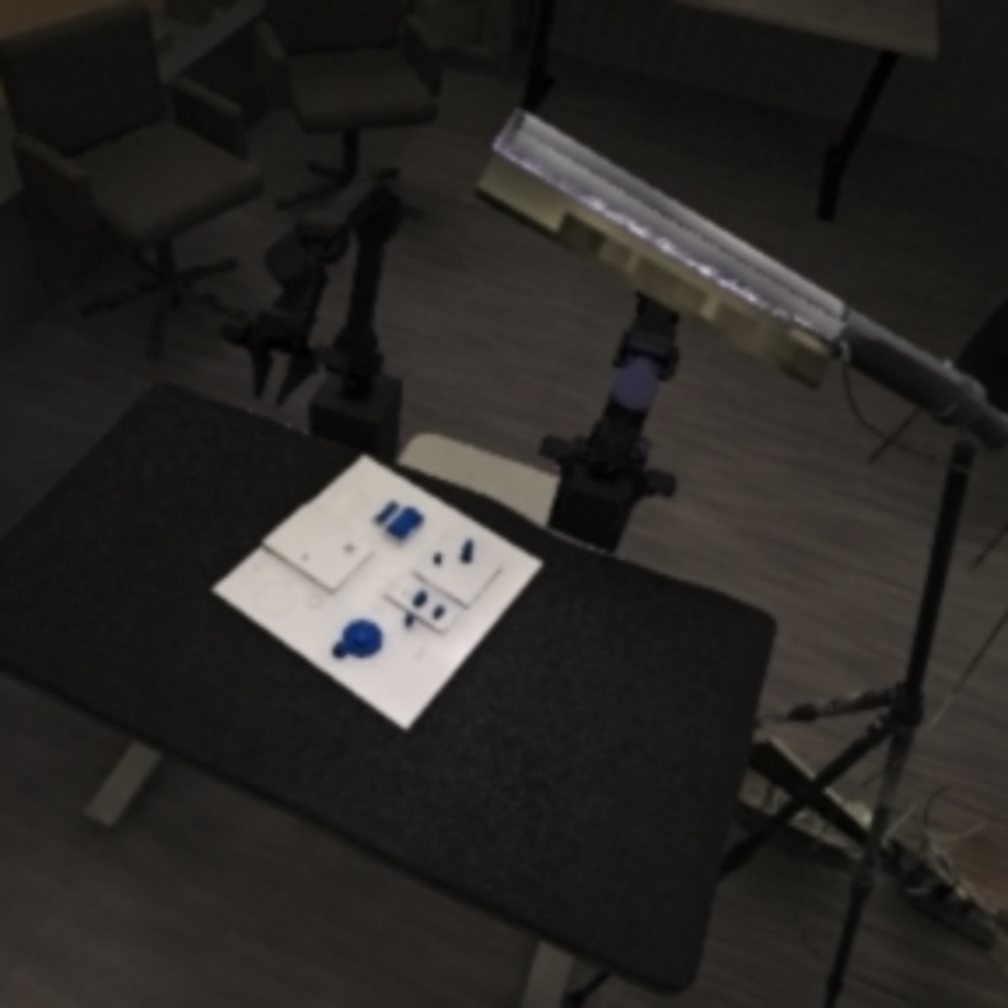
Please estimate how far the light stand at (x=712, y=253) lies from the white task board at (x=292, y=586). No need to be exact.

About 85 cm apart.

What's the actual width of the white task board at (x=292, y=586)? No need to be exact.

Around 38 cm, I'd say.

